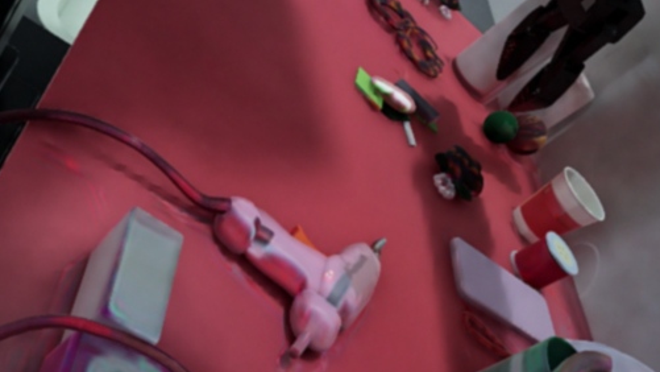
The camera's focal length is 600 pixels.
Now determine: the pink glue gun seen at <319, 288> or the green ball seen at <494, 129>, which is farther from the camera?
green ball
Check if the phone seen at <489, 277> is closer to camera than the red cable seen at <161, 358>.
no
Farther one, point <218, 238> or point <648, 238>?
point <648, 238>
